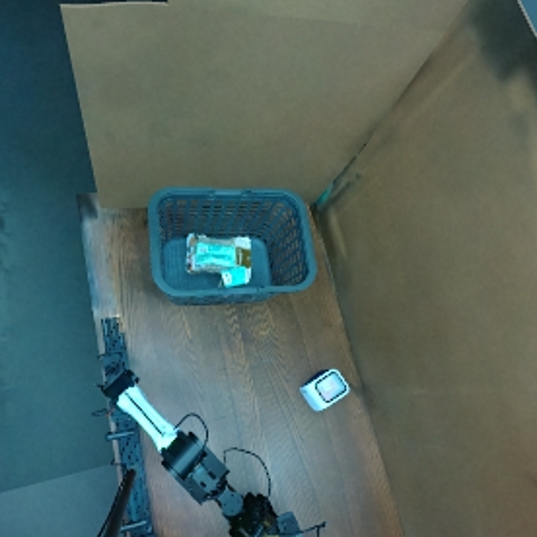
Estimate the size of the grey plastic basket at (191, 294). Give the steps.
Actual span: about 43.9 cm
Edges: (149, 246), (312, 246)
Span in pixels = 312 - 149 = 163 px
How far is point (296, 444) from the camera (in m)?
1.143
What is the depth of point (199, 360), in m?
1.149
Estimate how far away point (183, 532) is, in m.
1.020
